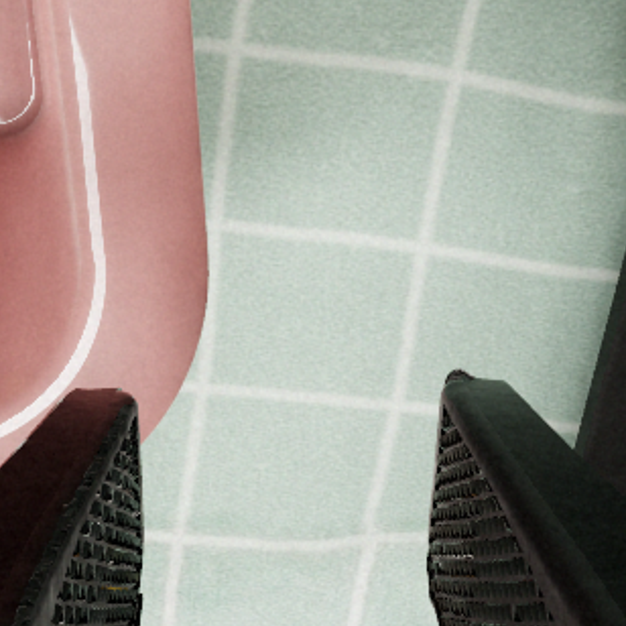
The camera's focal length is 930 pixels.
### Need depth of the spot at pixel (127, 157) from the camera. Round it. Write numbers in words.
eleven centimetres

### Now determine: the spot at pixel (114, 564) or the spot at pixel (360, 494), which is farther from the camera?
the spot at pixel (360, 494)

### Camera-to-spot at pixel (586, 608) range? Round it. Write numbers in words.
six centimetres

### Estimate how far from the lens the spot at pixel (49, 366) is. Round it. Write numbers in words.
twelve centimetres

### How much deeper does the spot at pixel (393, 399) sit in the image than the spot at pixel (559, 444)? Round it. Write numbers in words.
thirteen centimetres

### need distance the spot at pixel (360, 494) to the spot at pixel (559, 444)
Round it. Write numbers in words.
fifteen centimetres

